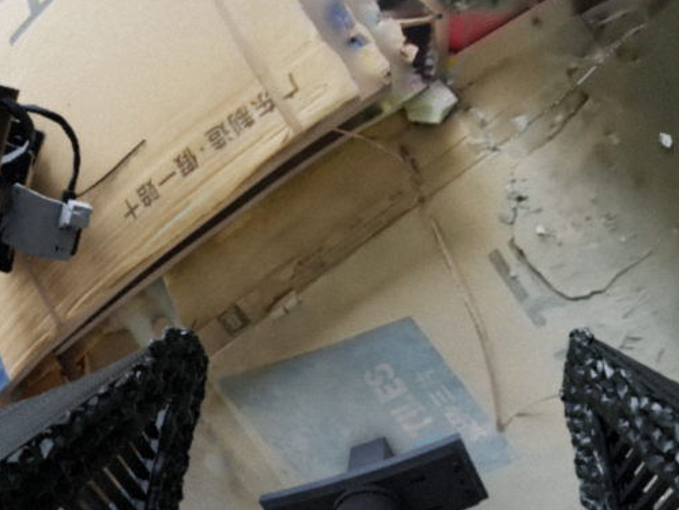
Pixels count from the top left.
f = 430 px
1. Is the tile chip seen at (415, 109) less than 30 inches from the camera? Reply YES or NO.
YES
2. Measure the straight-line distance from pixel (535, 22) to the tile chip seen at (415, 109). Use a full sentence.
As the crow flies, pixel (535, 22) to the tile chip seen at (415, 109) is 7.1 inches.
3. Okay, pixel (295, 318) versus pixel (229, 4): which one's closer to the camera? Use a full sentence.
Comparing pixel (295, 318) and pixel (229, 4), the smaller distance from the camera belongs to pixel (229, 4).
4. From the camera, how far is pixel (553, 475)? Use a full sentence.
Along the camera's viewing axis, pixel (553, 475) is 17.6 inches out.
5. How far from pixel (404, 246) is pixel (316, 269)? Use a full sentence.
A string stretched from pixel (316, 269) to pixel (404, 246) would measure 3.8 inches.
